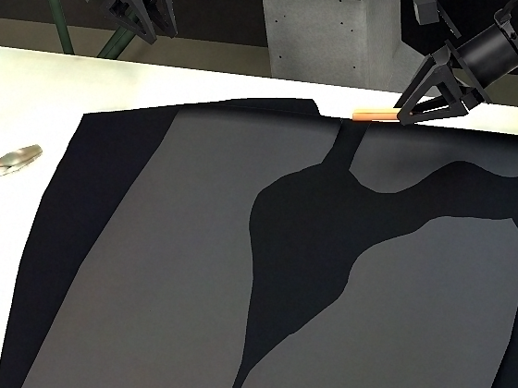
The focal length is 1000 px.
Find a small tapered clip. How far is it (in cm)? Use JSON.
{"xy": [19, 154], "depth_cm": 145.4}
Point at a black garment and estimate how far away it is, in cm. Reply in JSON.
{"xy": [176, 272], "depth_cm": 118.4}
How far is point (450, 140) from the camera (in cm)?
131.6
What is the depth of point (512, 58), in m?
1.15
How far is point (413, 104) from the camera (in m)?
1.18
